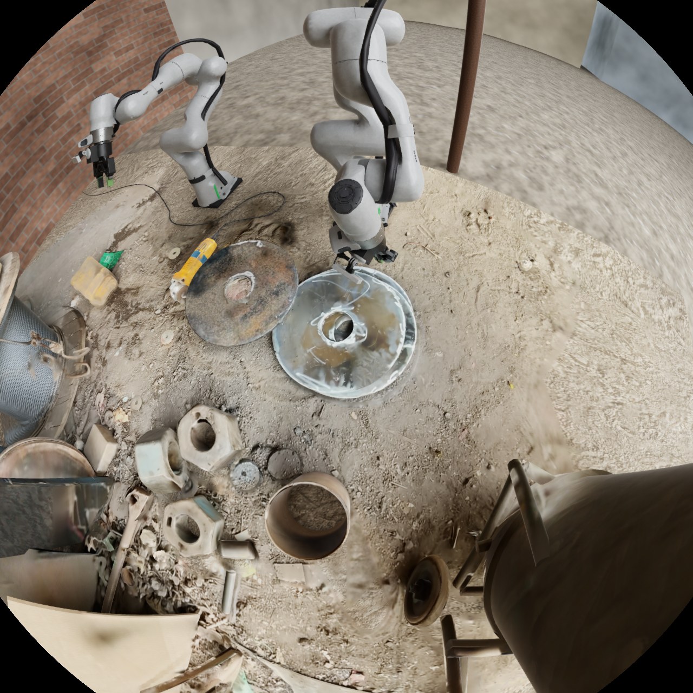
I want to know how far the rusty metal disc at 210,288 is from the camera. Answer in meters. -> 0.838 m
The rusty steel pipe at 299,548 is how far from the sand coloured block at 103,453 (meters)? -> 0.709 m
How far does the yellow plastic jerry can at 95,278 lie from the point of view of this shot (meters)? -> 0.917 m
